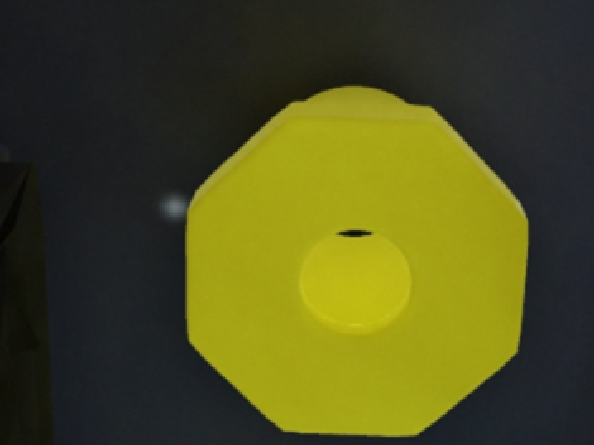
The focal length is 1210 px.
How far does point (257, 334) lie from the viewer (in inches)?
3.29

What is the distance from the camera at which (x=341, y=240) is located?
10.9 cm

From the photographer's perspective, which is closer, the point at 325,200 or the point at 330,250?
the point at 325,200

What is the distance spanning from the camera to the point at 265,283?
8.2 cm

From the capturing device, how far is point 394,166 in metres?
0.079

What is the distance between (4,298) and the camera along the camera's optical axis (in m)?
0.067

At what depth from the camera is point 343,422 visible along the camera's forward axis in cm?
8.5

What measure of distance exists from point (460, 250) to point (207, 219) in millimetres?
17

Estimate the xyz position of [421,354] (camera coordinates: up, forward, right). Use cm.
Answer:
(-0.9, 8.3, 0.9)

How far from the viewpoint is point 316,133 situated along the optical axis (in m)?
0.079

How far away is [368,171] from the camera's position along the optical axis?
0.261ft

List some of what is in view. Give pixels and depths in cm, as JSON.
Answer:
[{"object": "yellow end plug", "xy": [340, 363], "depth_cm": 8.4}]

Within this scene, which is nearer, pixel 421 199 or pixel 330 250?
pixel 421 199

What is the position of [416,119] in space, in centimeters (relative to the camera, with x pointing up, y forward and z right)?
(0.7, 7.9, 0.8)

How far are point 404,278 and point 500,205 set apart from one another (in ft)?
0.058

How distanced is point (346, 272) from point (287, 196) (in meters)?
0.023
